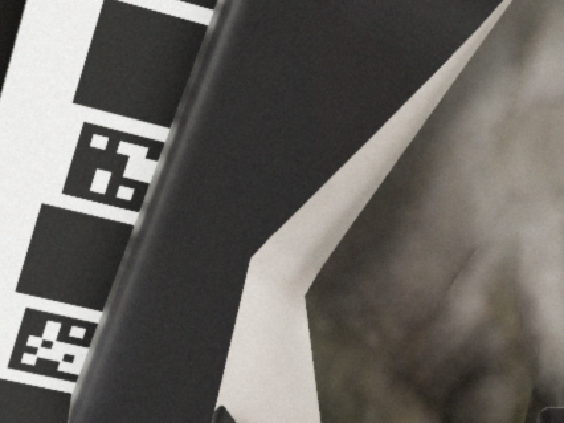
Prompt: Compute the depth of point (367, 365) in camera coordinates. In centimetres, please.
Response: Roughly 9.6 centimetres from the viewpoint.

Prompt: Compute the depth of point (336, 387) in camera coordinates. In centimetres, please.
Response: Roughly 9.1 centimetres from the viewpoint.

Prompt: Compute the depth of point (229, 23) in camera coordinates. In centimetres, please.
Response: Roughly 22.2 centimetres from the viewpoint.

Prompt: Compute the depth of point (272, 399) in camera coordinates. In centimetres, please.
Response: Roughly 9.8 centimetres from the viewpoint.

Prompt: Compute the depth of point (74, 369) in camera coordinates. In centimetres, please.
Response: Roughly 27.7 centimetres from the viewpoint.

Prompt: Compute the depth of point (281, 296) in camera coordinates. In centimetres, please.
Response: Roughly 9.7 centimetres from the viewpoint.

